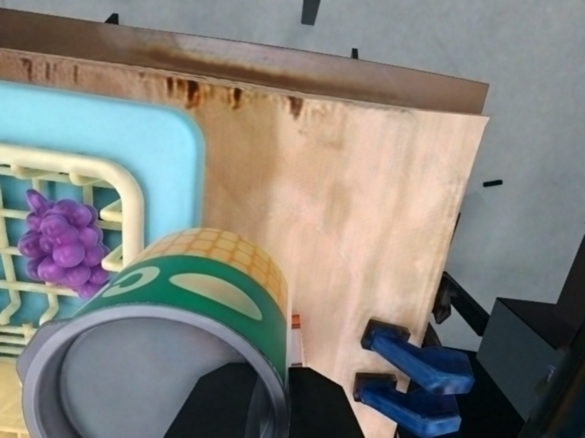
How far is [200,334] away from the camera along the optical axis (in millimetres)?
83

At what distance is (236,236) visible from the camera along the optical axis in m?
0.122

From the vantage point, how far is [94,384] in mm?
88

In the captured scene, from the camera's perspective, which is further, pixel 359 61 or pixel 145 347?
pixel 359 61

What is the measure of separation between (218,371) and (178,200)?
92 millimetres

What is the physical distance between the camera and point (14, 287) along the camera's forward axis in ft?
0.710

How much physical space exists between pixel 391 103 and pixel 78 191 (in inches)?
8.28

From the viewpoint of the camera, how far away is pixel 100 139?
0.480 ft

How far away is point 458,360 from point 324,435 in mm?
229

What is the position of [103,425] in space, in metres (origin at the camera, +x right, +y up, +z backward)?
(-0.051, -0.056, -0.092)

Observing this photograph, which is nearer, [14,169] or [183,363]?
[183,363]

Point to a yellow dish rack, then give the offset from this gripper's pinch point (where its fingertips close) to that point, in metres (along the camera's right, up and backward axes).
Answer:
(91, 166), offset (-0.080, 0.070, -0.053)

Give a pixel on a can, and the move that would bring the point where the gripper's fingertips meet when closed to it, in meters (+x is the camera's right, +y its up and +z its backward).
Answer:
(250, 282), offset (-0.008, 0.029, -0.010)

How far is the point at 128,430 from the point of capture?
0.093m

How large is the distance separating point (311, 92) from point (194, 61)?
0.263 ft

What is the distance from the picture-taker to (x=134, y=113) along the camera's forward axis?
0.470ft

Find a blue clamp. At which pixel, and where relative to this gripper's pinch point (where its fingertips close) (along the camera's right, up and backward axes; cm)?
(376,389), offset (7.2, -9.0, -18.4)

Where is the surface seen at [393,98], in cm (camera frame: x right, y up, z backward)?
(6.9, 8.3, -23.2)

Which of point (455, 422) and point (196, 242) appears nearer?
point (196, 242)

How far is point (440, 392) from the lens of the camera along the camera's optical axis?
0.231 meters

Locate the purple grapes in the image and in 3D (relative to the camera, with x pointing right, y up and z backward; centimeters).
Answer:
(57, 247), at (-11.7, -1.4, -16.9)
